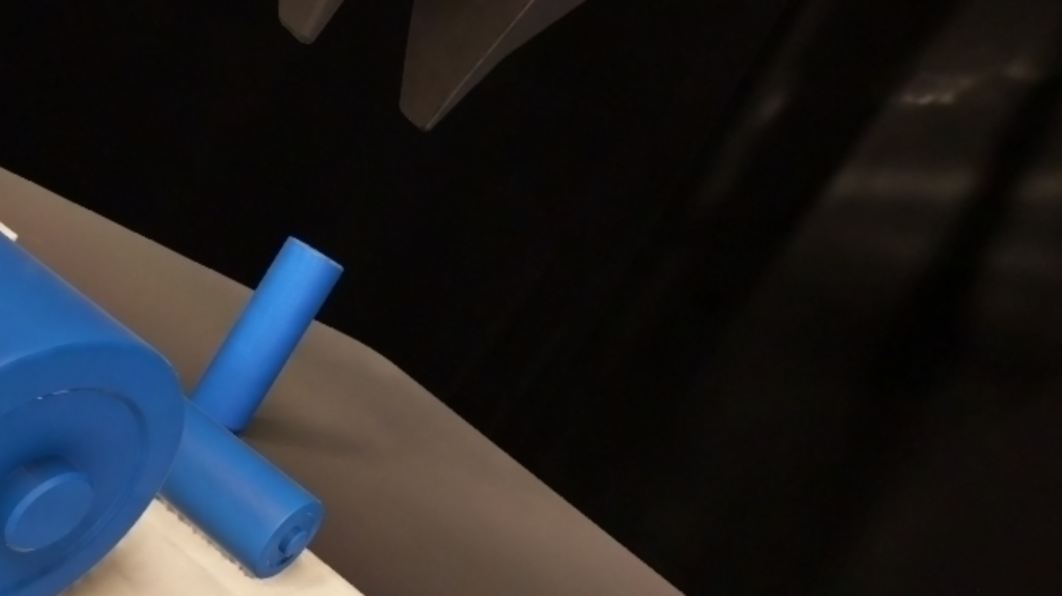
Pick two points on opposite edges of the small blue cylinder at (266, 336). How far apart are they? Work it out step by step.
Real span ≈ 1.5 cm
Edge pixels: (237, 318), (291, 352)
Apparent span = √((291 - 237)² + (352 - 318)²) = 64 px
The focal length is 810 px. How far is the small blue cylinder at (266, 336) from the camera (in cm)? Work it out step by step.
Depth = focal length · real span / apparent span = 810 · 1.5 / 64 = 19.0 cm
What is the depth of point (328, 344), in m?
0.44
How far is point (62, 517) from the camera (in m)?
0.07
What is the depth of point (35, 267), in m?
0.08
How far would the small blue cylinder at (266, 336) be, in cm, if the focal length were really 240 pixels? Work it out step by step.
Depth = focal length · real span / apparent span = 240 · 1.5 / 64 = 5.6 cm
